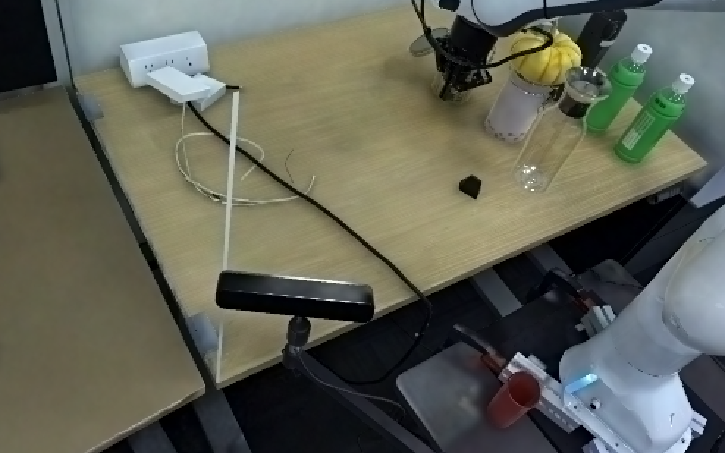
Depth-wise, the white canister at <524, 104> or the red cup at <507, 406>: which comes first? The red cup.
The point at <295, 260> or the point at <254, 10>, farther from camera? The point at <254, 10>.
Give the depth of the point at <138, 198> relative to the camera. 108 centimeters.
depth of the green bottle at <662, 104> 130 centimeters.
